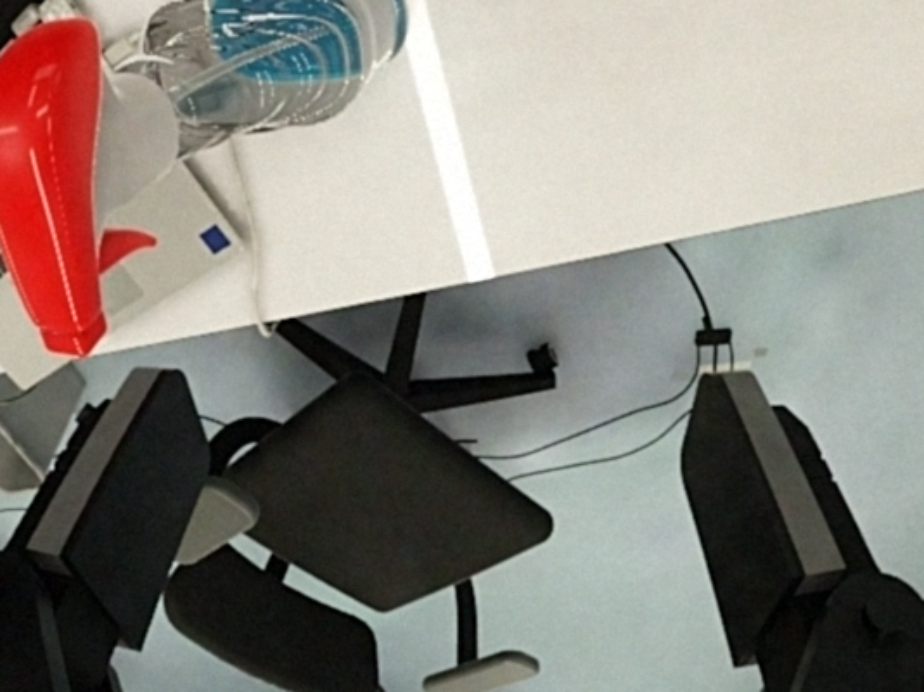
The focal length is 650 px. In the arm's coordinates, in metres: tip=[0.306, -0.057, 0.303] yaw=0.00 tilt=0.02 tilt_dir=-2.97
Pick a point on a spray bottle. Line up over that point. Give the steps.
Spray bottle: pixel (359, 16)
Where the gripper would land: (483, 36)
Offset right in the picture ≈ -0.048 m
Offset up in the picture ≈ 0.030 m
Picture right, in the arm's axes = (cos(yaw), sin(yaw)) = (cos(0.00), sin(0.00)) = (1.000, 0.000)
Picture up, in the arm's axes = (-sin(yaw), cos(yaw)) = (0.000, 1.000)
Move = offset right · picture right + offset up · picture up = -0.048 · (1.000, 0.000) + 0.030 · (0.000, 1.000) = (-0.048, 0.030) m
New position = tip + move = (0.306, -0.057) + (-0.048, 0.030) = (0.258, -0.027) m
Distance to move = √((-0.048)² + 0.030²) = 0.057 m
Lined up to begin with (within 0.02 m)? 0.057 ≥ 0.02, so no
